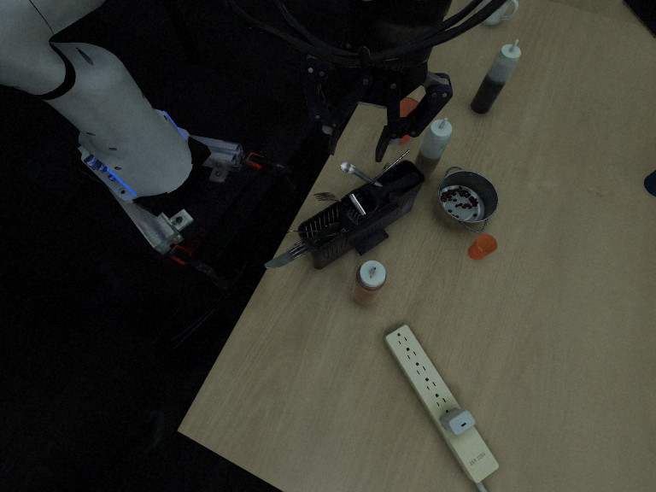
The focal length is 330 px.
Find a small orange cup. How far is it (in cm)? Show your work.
Position in the image: (477, 248)
Opposite edges: (468, 254), (494, 239)
Apparent span = √((494 − 468)² + (254 − 239)²) = 30 px
Real span ≈ 5.8 cm
Depth = focal length × real span ÷ apparent span = 330 × 5.8 ÷ 30 = 63.8 cm
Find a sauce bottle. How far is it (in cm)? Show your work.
Position in the image: (494, 74)
Opposite edges: (478, 113), (504, 62)
Apparent span = √((504 − 478)² + (113 − 62)²) = 57 px
Real span ≈ 13.4 cm
Depth = focal length × real span ÷ apparent span = 330 × 13.4 ÷ 57 = 77.6 cm
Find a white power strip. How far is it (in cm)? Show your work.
Position in the image: (471, 446)
Opposite edges: (427, 412), (452, 396)
Apparent span = √((452 − 427)² + (412 − 396)²) = 30 px
Real span ≈ 5.1 cm
Depth = focal length × real span ÷ apparent span = 330 × 5.1 ÷ 30 = 56.1 cm
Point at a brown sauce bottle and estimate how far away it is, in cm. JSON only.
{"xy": [364, 300], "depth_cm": 59.2}
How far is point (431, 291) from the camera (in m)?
0.66
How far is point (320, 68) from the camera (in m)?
0.29
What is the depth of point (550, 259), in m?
0.68
